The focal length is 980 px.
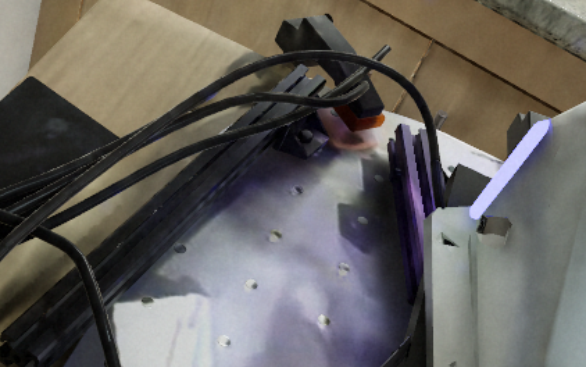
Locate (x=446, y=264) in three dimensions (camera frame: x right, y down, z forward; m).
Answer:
(0.075, 0.040, 0.485)

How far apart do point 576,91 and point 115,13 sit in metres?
0.537

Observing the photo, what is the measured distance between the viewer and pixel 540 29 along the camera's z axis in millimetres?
934

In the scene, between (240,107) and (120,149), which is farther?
(240,107)

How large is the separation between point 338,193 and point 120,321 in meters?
0.165

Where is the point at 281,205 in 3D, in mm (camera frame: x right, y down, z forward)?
(-7, 12, 540)

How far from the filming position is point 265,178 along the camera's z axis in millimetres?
551

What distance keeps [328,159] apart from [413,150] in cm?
5.0

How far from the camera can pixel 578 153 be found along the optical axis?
0.435 meters

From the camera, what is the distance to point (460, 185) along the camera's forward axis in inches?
21.35

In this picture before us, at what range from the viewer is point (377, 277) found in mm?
527

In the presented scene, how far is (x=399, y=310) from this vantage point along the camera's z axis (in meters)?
0.515

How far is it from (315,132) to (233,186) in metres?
0.070

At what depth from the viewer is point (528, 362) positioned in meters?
0.396

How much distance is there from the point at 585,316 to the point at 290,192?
20.2cm

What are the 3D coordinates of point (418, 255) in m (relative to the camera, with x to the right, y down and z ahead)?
(0.065, 0.037, 0.514)

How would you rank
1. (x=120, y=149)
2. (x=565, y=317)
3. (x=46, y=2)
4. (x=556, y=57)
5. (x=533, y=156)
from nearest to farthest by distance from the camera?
(x=565, y=317) → (x=120, y=149) → (x=533, y=156) → (x=556, y=57) → (x=46, y=2)

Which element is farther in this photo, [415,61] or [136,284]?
[415,61]

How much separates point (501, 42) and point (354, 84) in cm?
43.8

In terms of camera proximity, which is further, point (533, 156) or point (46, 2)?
point (46, 2)

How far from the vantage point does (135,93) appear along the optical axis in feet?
1.889

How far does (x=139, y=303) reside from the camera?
461mm

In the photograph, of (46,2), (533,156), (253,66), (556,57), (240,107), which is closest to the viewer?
(533,156)
